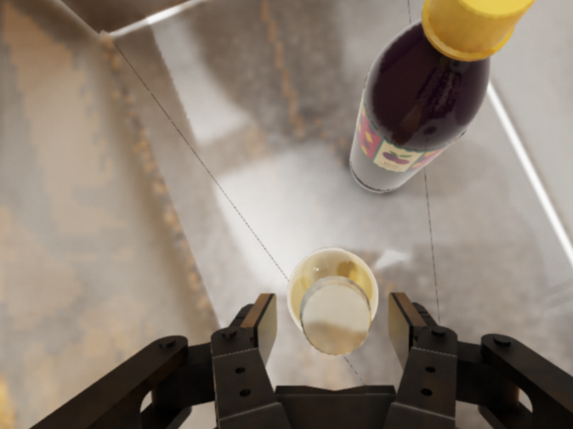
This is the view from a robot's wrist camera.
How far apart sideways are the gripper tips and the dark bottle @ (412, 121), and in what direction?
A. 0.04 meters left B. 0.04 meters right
B
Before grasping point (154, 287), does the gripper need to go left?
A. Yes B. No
A
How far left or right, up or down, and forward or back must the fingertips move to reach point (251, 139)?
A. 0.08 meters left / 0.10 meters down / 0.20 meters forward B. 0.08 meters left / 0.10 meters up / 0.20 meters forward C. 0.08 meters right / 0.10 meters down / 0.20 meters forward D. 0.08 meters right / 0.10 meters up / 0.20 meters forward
B
